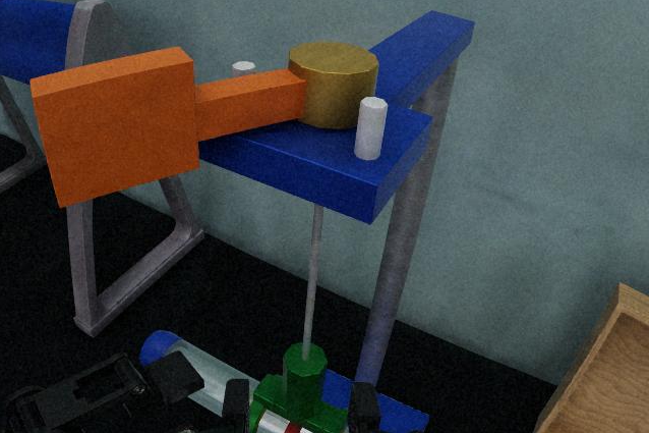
fingertips to point <186, 24>, forward component along the approach axis only?
31.4 centimetres

in gripper-cam coordinates, is point <186, 24> an up move or a down move?
Up

How far left/right must the TCP travel to sit in line with point <186, 24>?
Left 9.2 centimetres

